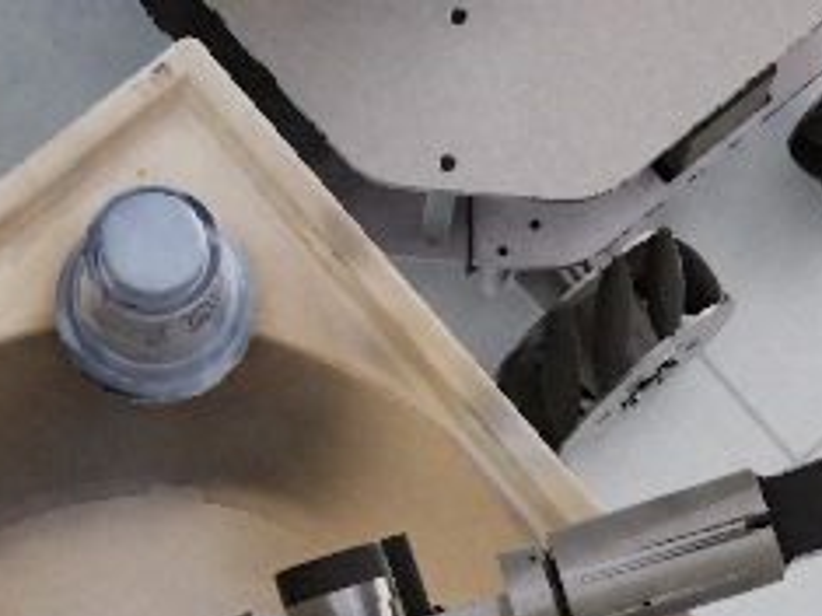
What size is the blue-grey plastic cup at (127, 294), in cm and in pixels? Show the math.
Physical size ≈ 10.1 cm
Opposite edges: (56, 294), (254, 294)
Size in the image = 254 - 56 = 198 px
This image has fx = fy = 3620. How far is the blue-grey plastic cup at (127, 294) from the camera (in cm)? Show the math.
Distance = focal length * physical size / size in the image = 3620 * 10.1 / 198 = 184.7 cm
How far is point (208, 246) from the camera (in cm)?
178.0
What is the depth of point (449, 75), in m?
2.557
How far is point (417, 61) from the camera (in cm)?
255.9
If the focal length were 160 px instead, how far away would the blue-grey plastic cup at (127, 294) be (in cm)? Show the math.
Distance = focal length * physical size / size in the image = 160 * 10.1 / 198 = 8.2 cm
